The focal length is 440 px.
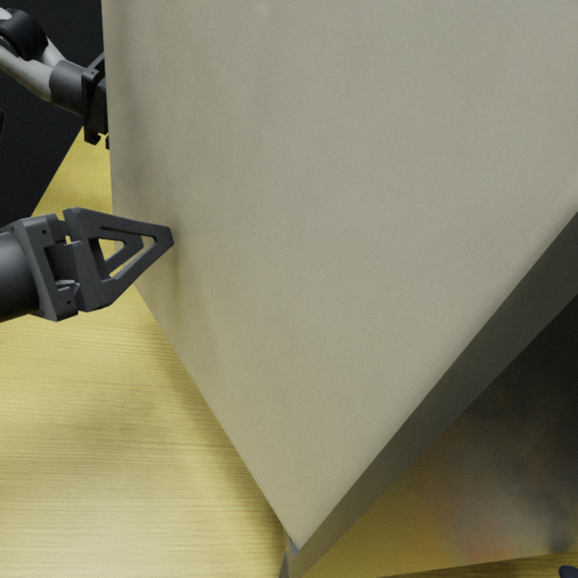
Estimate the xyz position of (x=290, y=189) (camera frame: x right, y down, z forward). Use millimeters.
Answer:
(1, -49, 213)

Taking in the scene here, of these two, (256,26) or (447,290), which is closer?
(447,290)

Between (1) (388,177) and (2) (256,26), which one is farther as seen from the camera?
(2) (256,26)

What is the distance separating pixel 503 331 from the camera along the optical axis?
13.5cm

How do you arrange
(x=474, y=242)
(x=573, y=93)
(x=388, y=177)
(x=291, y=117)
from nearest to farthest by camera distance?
(x=573, y=93) → (x=474, y=242) → (x=388, y=177) → (x=291, y=117)

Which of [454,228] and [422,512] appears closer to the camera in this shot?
[454,228]

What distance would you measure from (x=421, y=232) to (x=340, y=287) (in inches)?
2.16

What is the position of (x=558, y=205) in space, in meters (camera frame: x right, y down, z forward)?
(0.075, -0.023, 0.121)

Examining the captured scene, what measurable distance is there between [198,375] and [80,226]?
6.87 inches

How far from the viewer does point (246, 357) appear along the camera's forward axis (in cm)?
30.5

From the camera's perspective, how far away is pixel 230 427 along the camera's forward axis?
1.203ft

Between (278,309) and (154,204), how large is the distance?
17.1 centimetres

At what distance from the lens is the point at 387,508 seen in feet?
0.71

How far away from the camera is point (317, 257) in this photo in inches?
8.31

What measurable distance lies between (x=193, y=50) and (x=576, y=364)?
24.2cm

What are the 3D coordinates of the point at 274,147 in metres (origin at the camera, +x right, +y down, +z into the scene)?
(-0.007, -0.070, 0.214)

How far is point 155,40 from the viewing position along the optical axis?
28.0 centimetres

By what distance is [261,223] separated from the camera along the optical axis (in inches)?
9.52

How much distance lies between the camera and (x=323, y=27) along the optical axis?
6.65 inches

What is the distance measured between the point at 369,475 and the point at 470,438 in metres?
0.07

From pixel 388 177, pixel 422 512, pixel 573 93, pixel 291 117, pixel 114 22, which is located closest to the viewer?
pixel 573 93

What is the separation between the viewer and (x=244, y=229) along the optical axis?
0.26 metres

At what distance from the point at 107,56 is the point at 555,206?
0.36m
